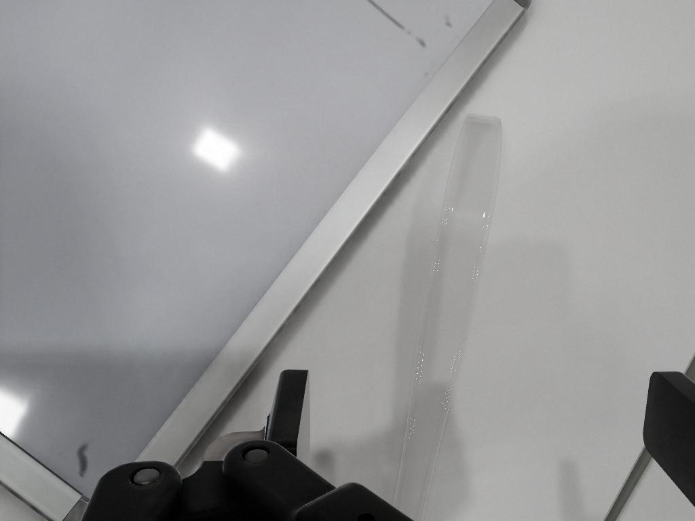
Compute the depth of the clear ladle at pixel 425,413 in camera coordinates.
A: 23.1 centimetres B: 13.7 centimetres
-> A
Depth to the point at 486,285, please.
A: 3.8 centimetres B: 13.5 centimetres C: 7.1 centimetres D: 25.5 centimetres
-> D
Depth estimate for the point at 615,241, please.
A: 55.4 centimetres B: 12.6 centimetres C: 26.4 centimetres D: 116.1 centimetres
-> C
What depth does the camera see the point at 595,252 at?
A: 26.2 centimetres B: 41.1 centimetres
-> A
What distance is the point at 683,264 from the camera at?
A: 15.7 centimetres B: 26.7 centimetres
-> B
